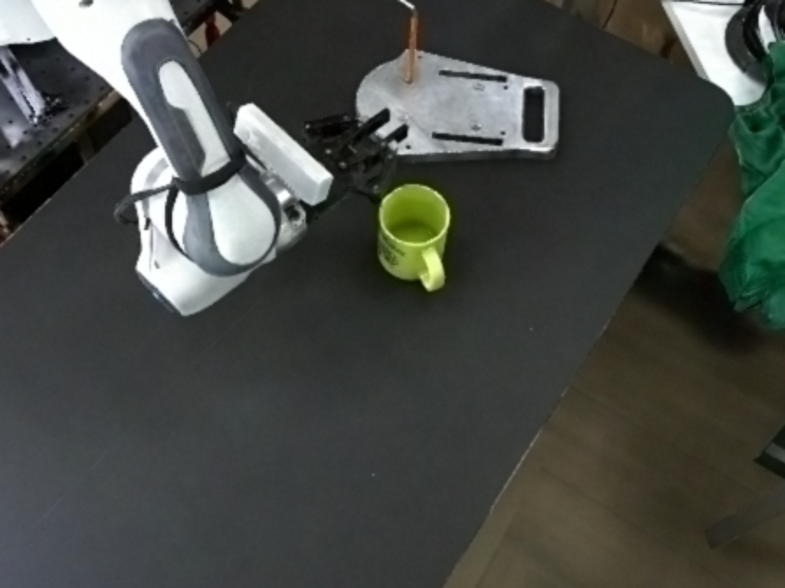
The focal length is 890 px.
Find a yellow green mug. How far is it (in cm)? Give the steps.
Pixel: (417, 255)
Edge pixels: (408, 278), (417, 184)
Span in the image = sqrt((417 - 408)**2 + (278 - 184)**2) = 94 px
Real span ~ 12.0 cm
Depth = focal length * real span / span in the image = 890 * 12.0 / 94 = 113.6 cm
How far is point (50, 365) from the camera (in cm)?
107.5
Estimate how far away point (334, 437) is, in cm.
102.6
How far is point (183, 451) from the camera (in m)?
1.020
